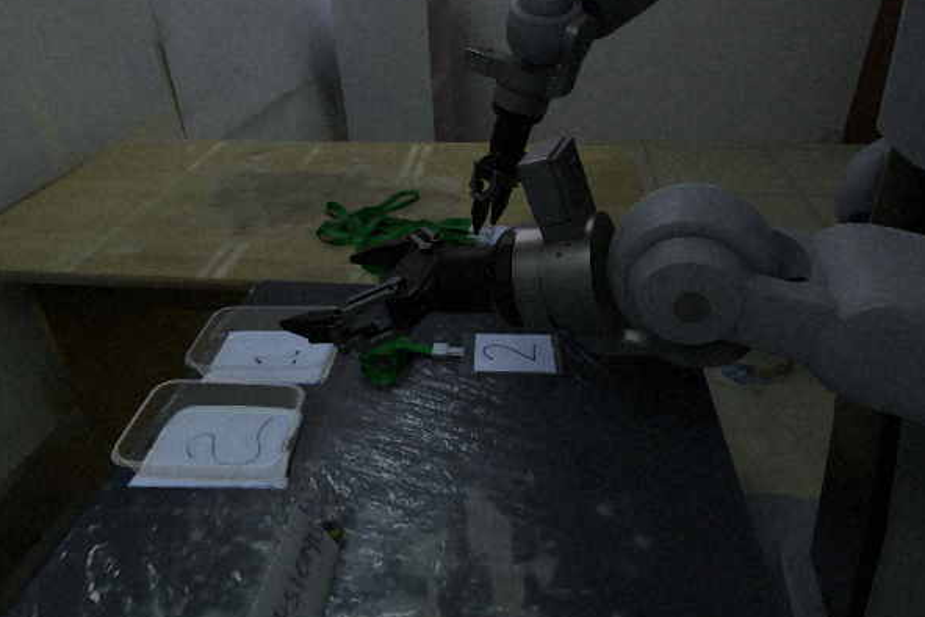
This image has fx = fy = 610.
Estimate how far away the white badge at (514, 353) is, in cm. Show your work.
Real span ~ 15.3 cm
Opposite edges: (432, 352), (560, 354)
Span in the image = sqrt((560 - 432)**2 + (354 - 352)**2) = 128 px
Distance = focal length * real span / span in the image = 610 * 15.3 / 128 = 72.9 cm
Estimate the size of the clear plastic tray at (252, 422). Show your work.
Real span ~ 17.1 cm
Opposite edges: (122, 434), (300, 434)
Span in the image = 300 - 122 = 178 px
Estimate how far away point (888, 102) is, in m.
0.547
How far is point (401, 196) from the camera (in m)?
1.144
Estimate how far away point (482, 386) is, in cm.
68.7
